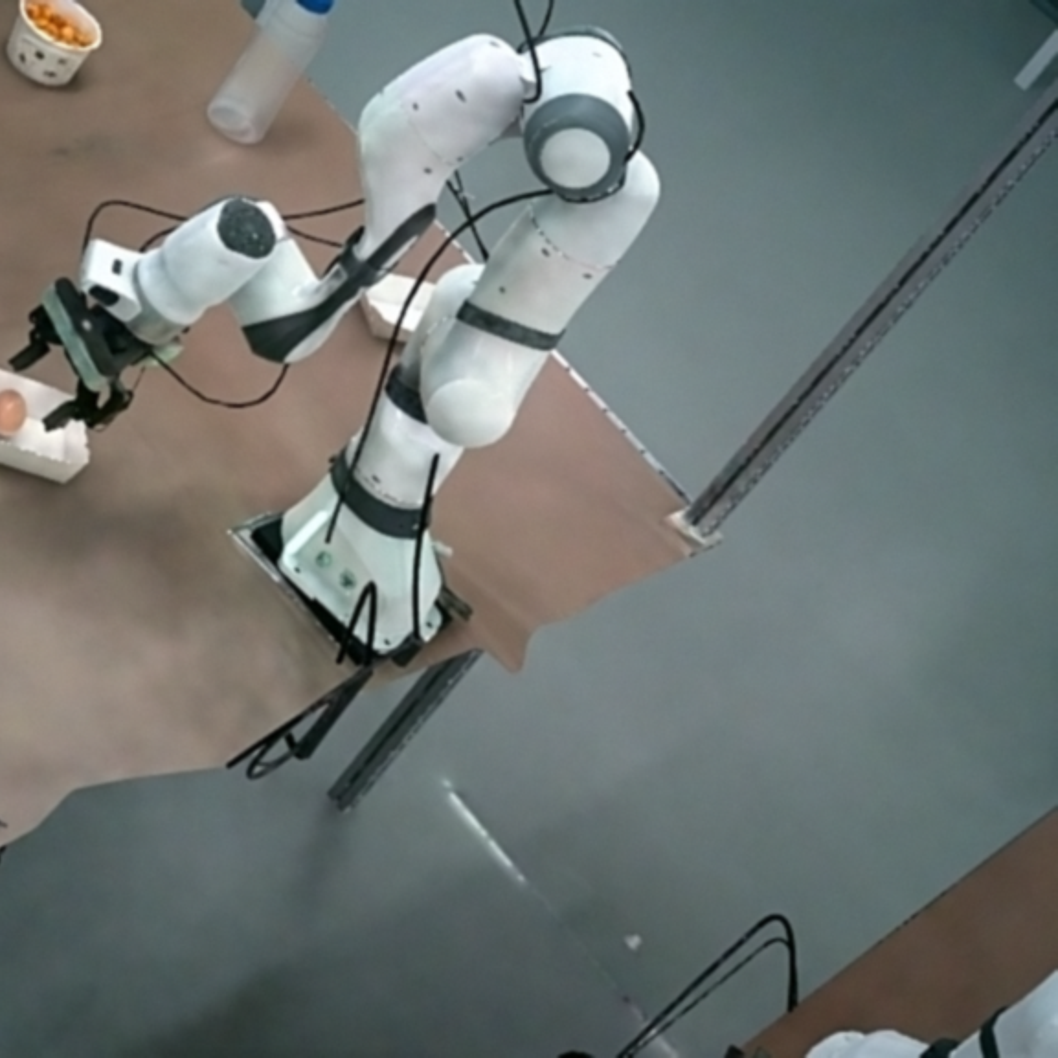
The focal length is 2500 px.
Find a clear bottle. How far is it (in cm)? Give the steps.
Position in the image: (243, 92)
Opposite edges: (239, 53), (293, 84)
Size in the image = sqrt((293 - 239)^2 + (84 - 53)^2) = 62 px
Actual size: about 8.5 cm
Depth = focal length * actual size / size in the image = 2500 * 8.5 / 62 = 342.7 cm
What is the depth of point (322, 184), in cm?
350.2
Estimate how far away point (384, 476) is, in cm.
280.1
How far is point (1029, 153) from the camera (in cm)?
293.1
